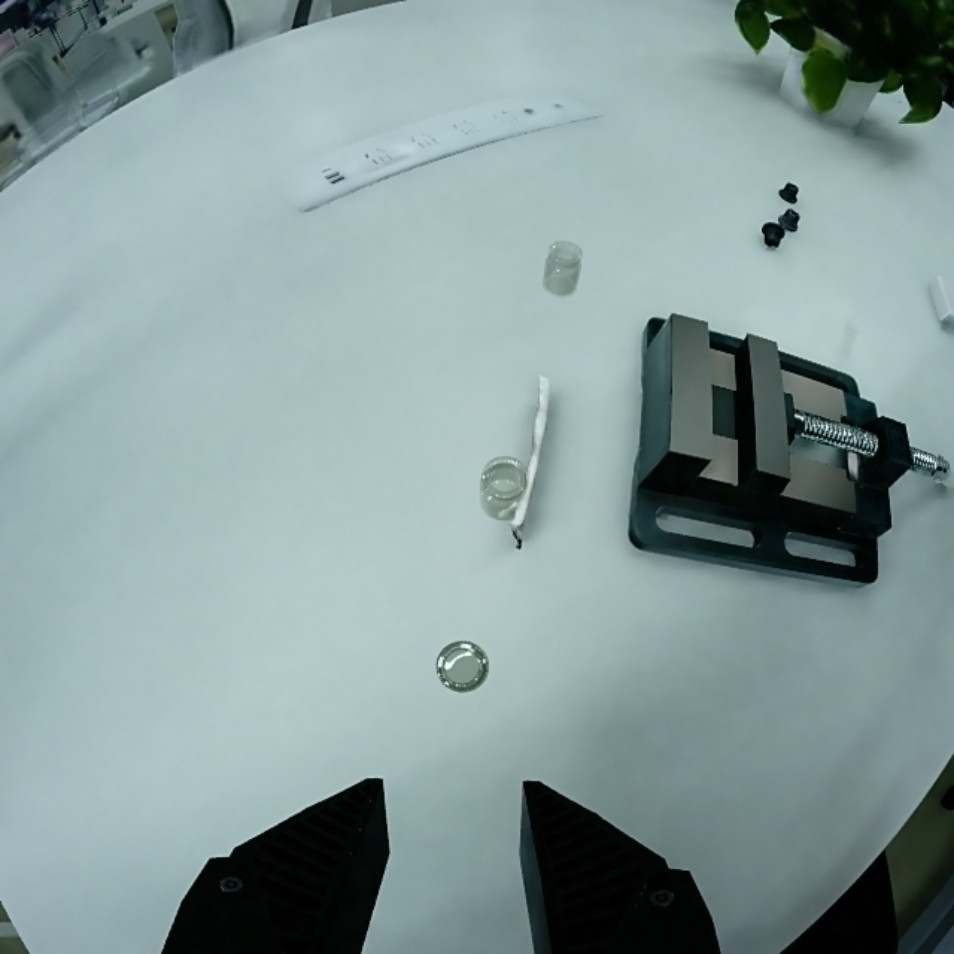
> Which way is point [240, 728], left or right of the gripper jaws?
Compared with the jaws, point [240, 728] is off to the left.
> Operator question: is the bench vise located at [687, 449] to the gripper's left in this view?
No.
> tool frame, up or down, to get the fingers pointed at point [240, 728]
For pointing at point [240, 728], the required vertical shift in the tool frame is down.
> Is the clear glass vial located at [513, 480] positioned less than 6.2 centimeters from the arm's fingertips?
No.
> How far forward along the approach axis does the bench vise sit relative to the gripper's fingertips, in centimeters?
The approach-axis offset between the TCP and the bench vise is 7.8 centimeters.
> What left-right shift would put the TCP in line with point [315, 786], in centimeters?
To line the gripper up with point [315, 786], it needs to move 6.6 centimeters to the left.
